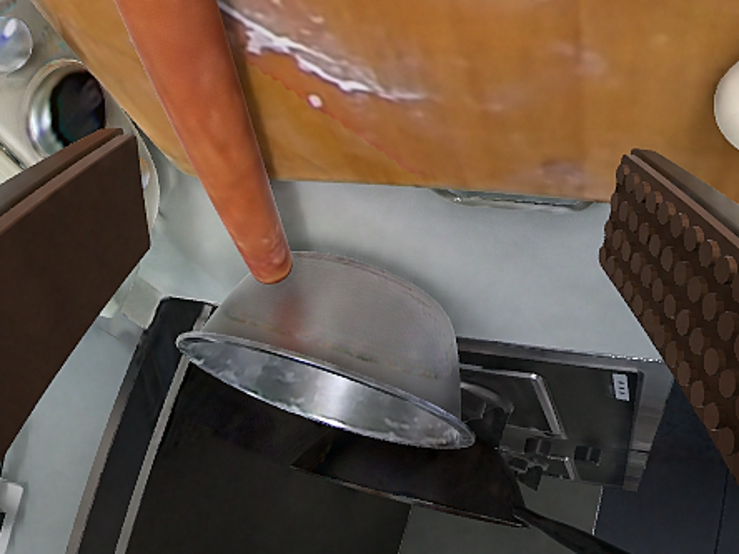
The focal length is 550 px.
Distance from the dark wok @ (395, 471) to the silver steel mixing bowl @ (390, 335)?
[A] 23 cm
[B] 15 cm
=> A
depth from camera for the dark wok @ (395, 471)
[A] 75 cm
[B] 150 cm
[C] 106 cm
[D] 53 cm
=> D
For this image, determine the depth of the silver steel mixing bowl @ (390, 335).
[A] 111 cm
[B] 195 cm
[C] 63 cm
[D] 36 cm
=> D
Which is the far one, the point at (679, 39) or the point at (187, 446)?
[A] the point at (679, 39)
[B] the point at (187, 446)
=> B
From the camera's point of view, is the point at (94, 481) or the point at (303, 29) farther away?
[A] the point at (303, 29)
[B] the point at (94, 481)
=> B
